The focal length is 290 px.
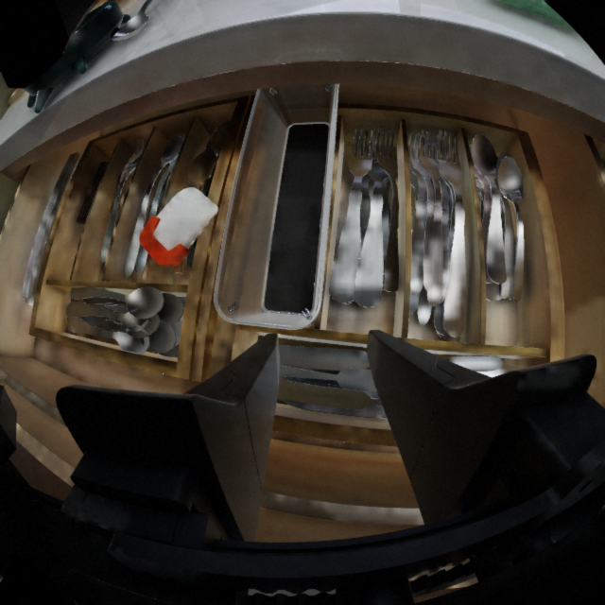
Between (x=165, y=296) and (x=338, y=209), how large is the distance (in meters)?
0.193

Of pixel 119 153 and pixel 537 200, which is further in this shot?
pixel 119 153

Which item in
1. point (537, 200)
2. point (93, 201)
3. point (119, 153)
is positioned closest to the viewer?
point (537, 200)

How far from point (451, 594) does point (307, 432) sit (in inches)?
7.81

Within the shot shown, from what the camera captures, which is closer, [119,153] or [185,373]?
[185,373]

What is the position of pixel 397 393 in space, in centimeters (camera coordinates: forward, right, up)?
(8.2, 2.9, -2.8)

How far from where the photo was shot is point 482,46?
0.095m

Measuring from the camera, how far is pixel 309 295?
246 mm

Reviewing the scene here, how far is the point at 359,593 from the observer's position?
0.086 ft

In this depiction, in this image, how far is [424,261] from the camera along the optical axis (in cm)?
22.8

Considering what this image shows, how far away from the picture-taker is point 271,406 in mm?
87

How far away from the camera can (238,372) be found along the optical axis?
0.071 meters

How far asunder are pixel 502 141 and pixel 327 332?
287 millimetres

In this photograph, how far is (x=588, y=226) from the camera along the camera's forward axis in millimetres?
175

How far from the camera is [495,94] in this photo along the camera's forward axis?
0.143m

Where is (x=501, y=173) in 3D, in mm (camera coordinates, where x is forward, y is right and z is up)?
(226, 202, 131)

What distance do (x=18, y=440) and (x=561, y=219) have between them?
56.7 cm
